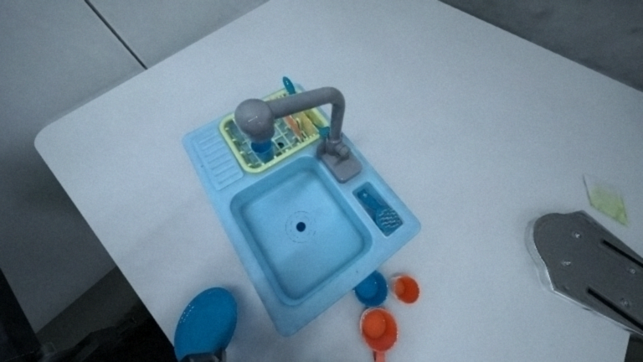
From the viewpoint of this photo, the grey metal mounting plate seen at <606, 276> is 372 mm away.
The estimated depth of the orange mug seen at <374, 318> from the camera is 356 mm.
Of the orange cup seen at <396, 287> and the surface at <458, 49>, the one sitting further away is the surface at <458, 49>.
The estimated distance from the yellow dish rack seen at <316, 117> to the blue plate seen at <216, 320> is 383 mm.
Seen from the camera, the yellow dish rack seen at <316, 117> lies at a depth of 408 mm.
